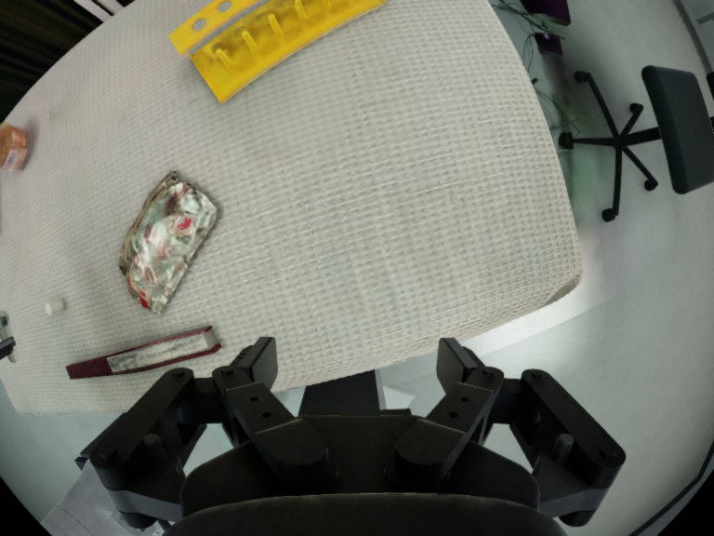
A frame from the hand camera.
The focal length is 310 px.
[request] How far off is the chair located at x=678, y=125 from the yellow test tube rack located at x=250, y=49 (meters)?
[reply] Around 1.198 meters.
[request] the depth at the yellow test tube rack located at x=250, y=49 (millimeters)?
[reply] Maybe 285 millimeters.
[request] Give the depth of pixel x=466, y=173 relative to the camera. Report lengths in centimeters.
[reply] 31.7 centimeters or so.
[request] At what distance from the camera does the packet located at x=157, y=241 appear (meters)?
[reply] Estimated at 0.298 meters.
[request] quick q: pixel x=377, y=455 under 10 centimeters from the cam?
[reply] yes
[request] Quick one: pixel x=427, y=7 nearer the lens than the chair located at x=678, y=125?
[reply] yes
